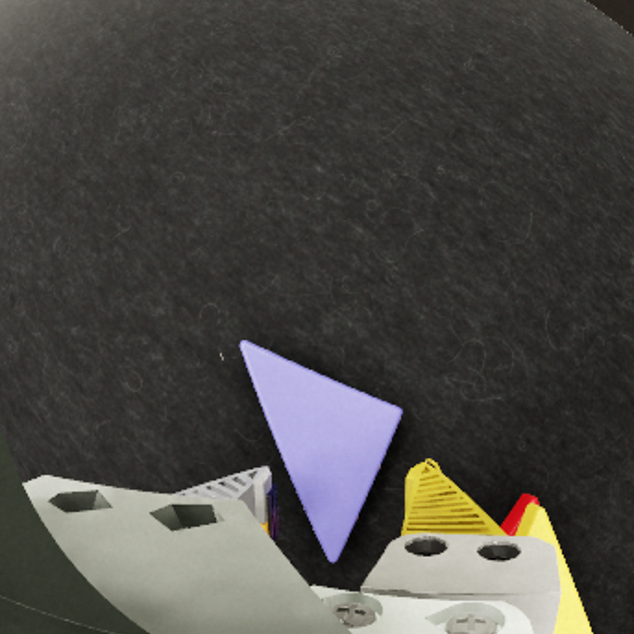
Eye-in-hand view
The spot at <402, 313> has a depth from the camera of 5in.
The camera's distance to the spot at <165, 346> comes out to 5in.
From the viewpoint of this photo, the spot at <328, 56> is 6in away.
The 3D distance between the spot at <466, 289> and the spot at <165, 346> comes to 4in.
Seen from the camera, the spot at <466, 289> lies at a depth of 5in.
